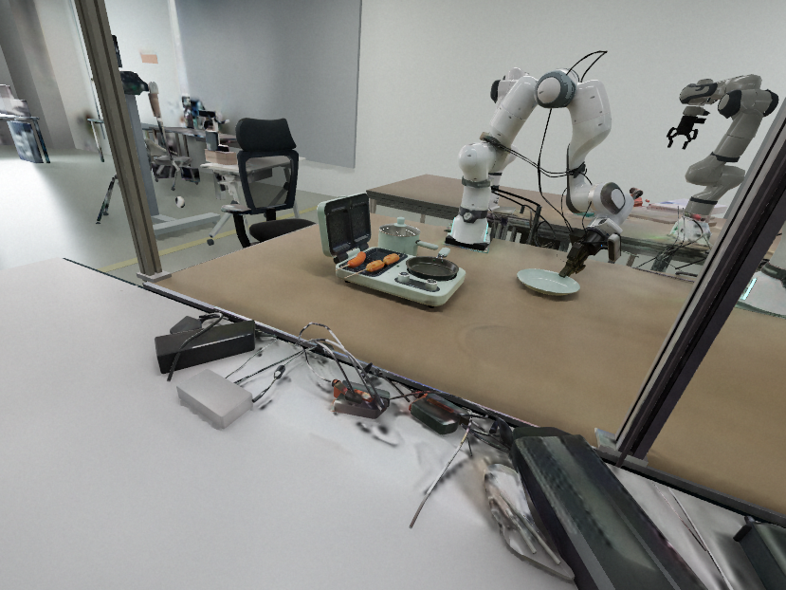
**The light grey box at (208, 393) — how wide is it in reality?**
roughly 7.0 cm

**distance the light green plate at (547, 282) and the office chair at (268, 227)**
About 188.5 cm apart.

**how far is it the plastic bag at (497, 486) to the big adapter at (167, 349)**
About 63.7 cm apart.

